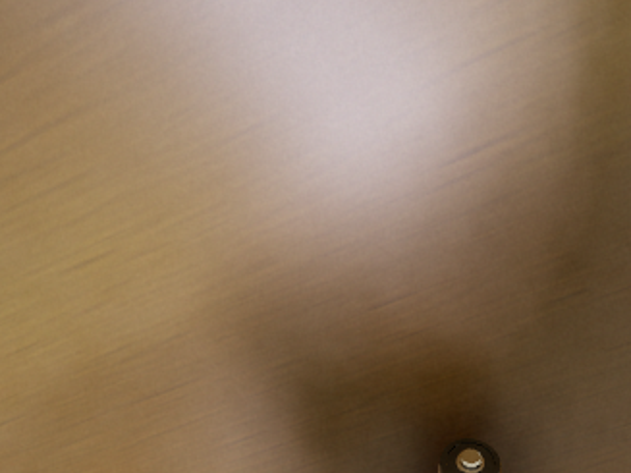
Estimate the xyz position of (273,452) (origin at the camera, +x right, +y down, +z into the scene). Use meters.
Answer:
(-0.008, 0.042, 0.120)

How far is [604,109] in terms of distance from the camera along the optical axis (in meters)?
0.079

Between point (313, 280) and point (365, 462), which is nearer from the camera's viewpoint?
point (313, 280)

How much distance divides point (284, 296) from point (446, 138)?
0.036 m

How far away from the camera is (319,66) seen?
8.1 cm

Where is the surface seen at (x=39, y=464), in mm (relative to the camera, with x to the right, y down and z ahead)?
(-53, 45, 129)

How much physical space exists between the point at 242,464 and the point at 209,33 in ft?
0.266

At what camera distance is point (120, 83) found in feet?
0.283

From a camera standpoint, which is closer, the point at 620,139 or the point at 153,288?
the point at 620,139

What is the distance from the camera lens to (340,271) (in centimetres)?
9.7

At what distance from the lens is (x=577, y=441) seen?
0.361ft

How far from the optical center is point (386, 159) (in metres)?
0.087

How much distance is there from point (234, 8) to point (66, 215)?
4.1 cm

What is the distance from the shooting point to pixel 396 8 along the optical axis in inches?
3.01

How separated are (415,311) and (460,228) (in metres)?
0.017

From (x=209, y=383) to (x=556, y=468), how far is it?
0.068 metres

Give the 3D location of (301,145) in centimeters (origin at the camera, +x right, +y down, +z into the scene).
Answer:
(-0.2, -1.2, 8.7)

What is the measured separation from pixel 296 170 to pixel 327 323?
2.7 centimetres

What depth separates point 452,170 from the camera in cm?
8.6

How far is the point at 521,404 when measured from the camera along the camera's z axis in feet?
0.351
